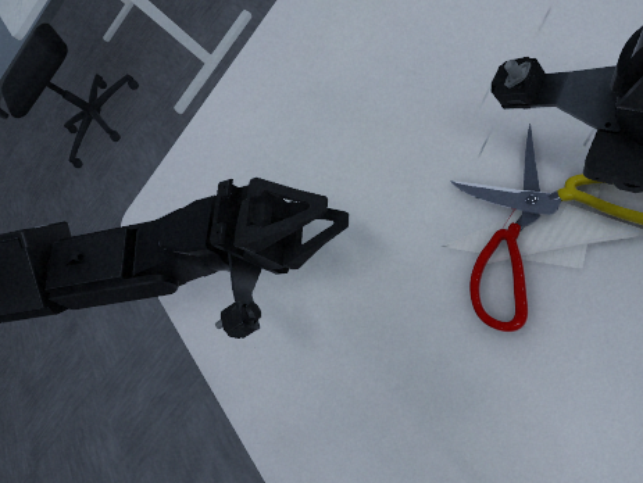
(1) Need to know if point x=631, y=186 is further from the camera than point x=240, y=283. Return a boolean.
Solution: False
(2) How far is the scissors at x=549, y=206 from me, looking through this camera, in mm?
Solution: 461
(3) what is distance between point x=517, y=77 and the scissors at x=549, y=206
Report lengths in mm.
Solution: 168
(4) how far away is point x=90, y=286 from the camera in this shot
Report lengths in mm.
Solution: 529
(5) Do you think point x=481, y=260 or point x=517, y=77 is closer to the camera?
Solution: point x=517, y=77
